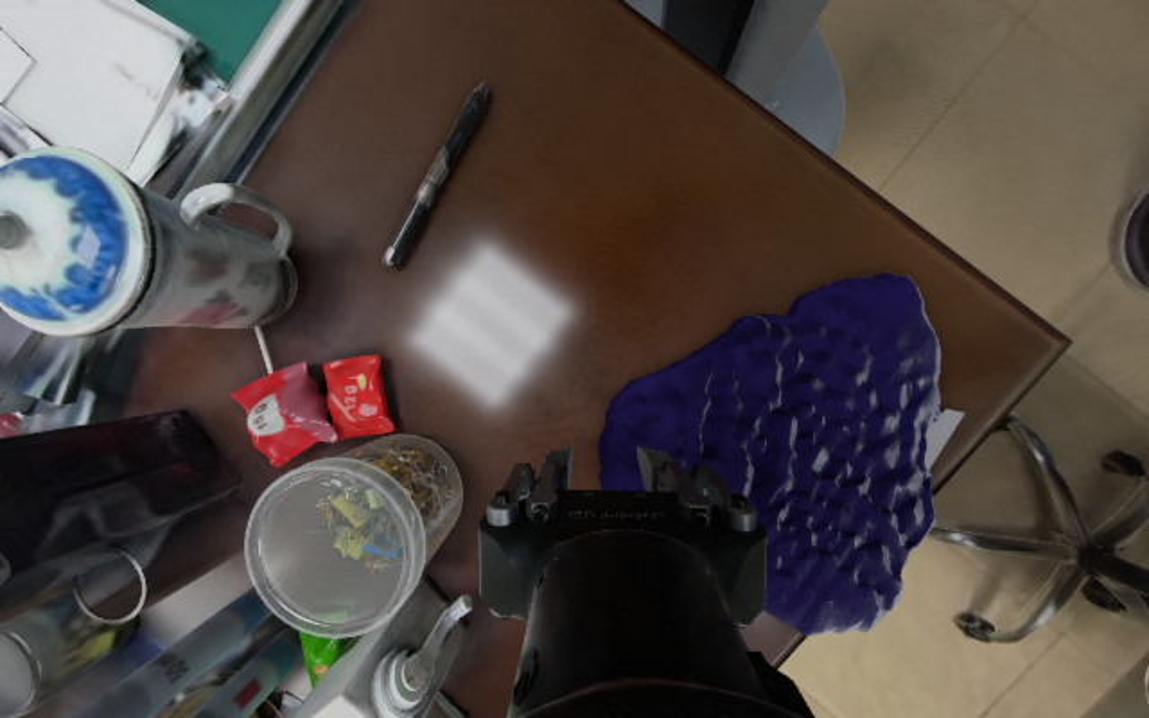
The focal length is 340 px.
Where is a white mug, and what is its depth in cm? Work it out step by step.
Position in the image: (234, 277)
Edge pixels: (187, 326), (205, 185)
Apparent size = √((205 - 187)² + (326 - 185)²) = 142 px
Physical size ≈ 8.2 cm
Depth = focal length · physical size / apparent size = 340 · 8.2 / 142 = 19.6 cm
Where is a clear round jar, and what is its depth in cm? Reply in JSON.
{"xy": [404, 465], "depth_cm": 21.0}
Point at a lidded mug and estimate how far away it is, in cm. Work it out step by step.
Position in the image: (72, 201)
Edge pixels: (78, 149), (78, 337)
Apparent size = 337 - 149 = 188 px
Physical size ≈ 8.7 cm
Depth = focal length · physical size / apparent size = 340 · 8.7 / 188 = 15.7 cm
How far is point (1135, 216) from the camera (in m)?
0.888
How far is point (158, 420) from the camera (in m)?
0.249
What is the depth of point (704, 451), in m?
0.243
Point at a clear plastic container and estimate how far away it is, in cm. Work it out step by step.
Position in the image: (304, 535)
Edge pixels: (261, 597), (410, 497)
Apparent size = √((410 - 261)² + (597 - 497)²) = 179 px
Physical size ≈ 9.9 cm
Depth = focal length · physical size / apparent size = 340 · 9.9 / 179 = 18.8 cm
